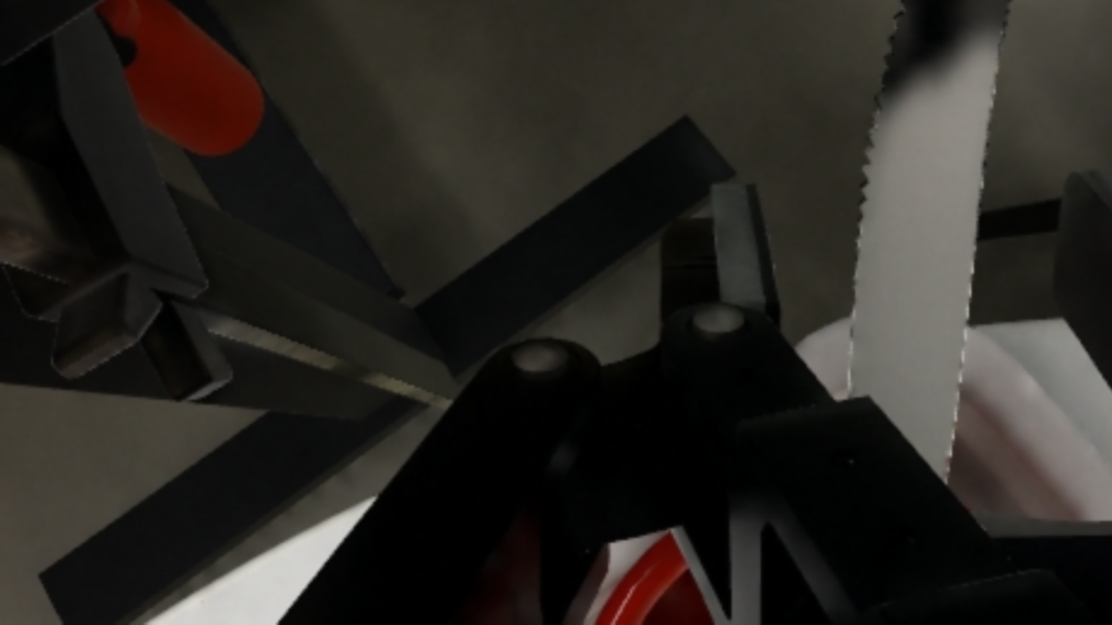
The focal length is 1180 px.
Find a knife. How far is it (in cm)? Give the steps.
Position in the image: (895, 345)
Edges: (865, 156), (983, 173)
Size in the image = √((983 - 865)² + (173 - 156)²) = 119 px
Physical size ≈ 1.6 cm
Distance = focal length · physical size / size in the image = 1180 · 1.6 / 119 = 15.9 cm
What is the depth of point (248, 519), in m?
0.887
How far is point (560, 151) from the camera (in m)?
1.054
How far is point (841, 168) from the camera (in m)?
1.035
